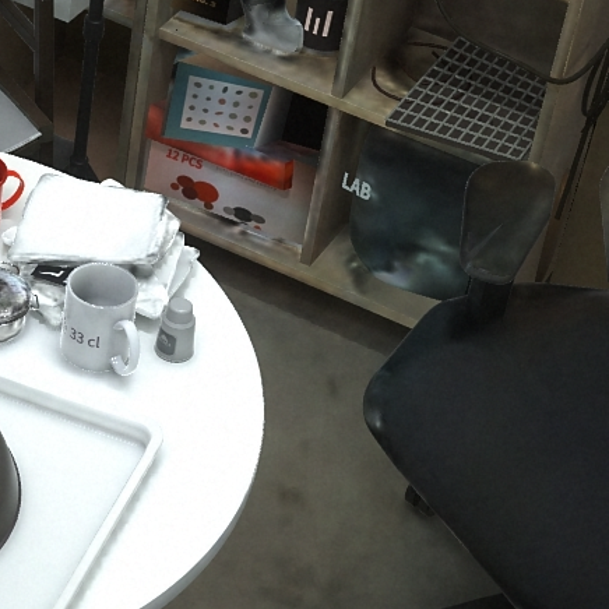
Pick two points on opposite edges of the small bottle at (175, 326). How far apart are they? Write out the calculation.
Actual span ~ 7.9 cm
Opposite edges: (173, 362), (177, 297)
Apparent span = sqrt((177 - 173)**2 + (362 - 297)**2) = 65 px
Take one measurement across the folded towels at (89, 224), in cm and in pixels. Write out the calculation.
Actual span ~ 17.4 cm
Opposite edges: (22, 215), (161, 235)
Apparent span = sqrt((161 - 22)**2 + (235 - 215)**2) = 140 px
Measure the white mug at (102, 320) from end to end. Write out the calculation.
Actual span ~ 12.4 cm
Opposite edges: (97, 371), (109, 264)
Apparent span = sqrt((109 - 97)**2 + (371 - 264)**2) = 108 px
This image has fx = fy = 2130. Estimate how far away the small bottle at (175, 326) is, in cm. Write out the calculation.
Distance = focal length * actual span / apparent span = 2130 * 7.9 / 65 = 258.9 cm
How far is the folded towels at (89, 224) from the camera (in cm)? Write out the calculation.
Distance = focal length * actual span / apparent span = 2130 * 17.4 / 140 = 264.7 cm
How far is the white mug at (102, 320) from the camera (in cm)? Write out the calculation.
Distance = focal length * actual span / apparent span = 2130 * 12.4 / 108 = 244.6 cm
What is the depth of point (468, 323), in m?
2.866
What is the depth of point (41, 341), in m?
2.484
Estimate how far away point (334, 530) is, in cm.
328.6
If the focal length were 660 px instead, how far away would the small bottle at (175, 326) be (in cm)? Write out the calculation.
Distance = focal length * actual span / apparent span = 660 * 7.9 / 65 = 80.2 cm
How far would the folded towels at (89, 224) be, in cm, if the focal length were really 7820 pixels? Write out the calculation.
Distance = focal length * actual span / apparent span = 7820 * 17.4 / 140 = 971.9 cm
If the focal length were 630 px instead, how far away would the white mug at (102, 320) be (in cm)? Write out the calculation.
Distance = focal length * actual span / apparent span = 630 * 12.4 / 108 = 72.3 cm
